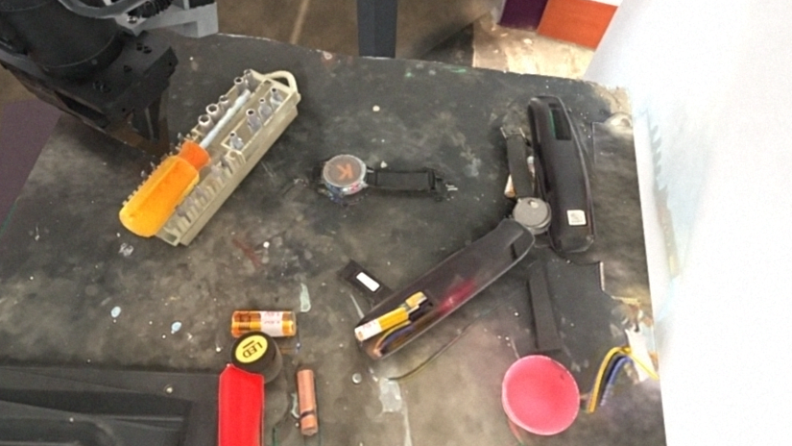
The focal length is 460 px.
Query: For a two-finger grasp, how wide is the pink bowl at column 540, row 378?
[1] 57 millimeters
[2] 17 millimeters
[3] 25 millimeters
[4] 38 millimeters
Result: 1
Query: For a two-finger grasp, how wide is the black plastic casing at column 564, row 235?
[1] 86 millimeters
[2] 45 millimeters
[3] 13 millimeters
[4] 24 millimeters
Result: 2
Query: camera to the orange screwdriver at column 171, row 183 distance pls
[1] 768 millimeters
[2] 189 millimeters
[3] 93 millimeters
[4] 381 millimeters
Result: 4
